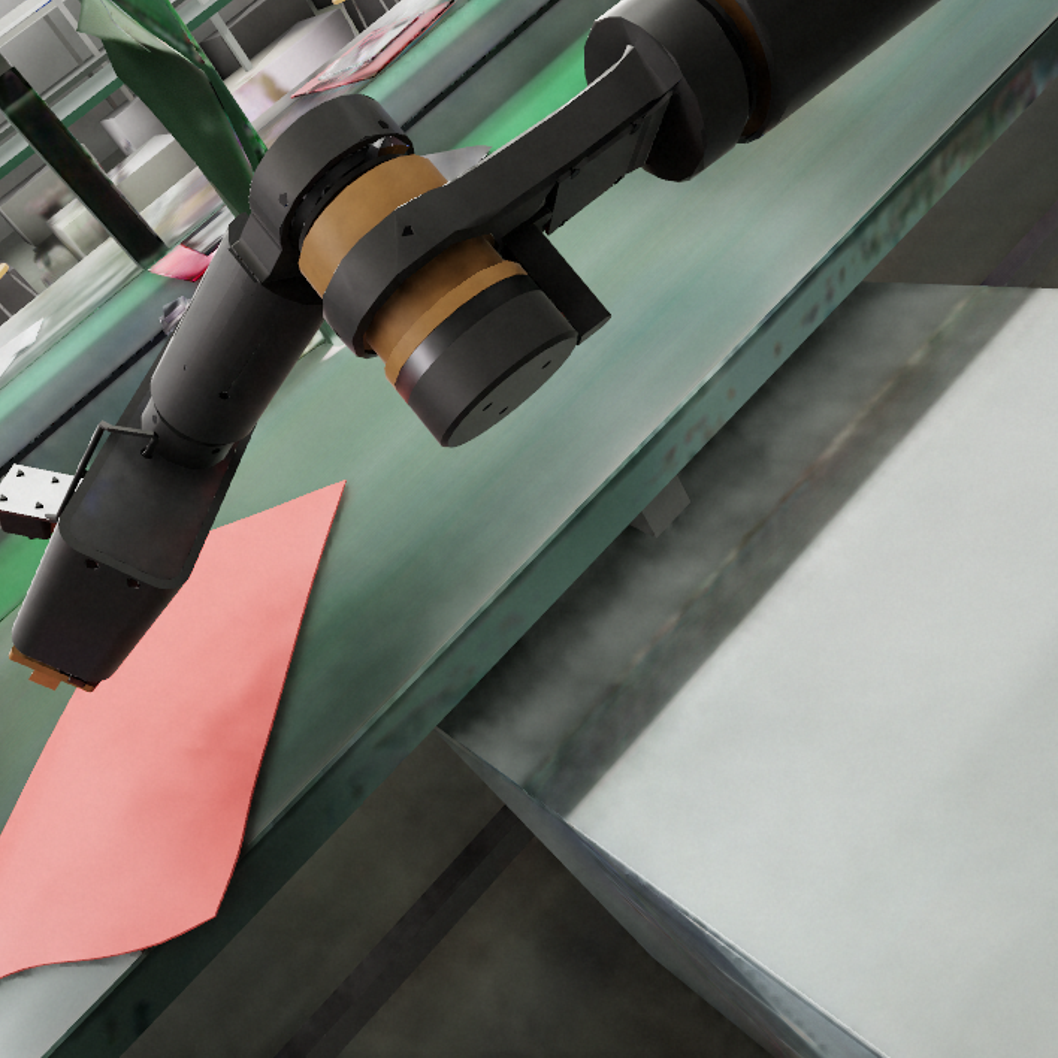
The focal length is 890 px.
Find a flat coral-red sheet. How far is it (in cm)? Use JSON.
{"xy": [178, 713], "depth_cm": 48.8}
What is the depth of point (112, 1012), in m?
0.39
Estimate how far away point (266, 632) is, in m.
0.50
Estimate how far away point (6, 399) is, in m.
1.20
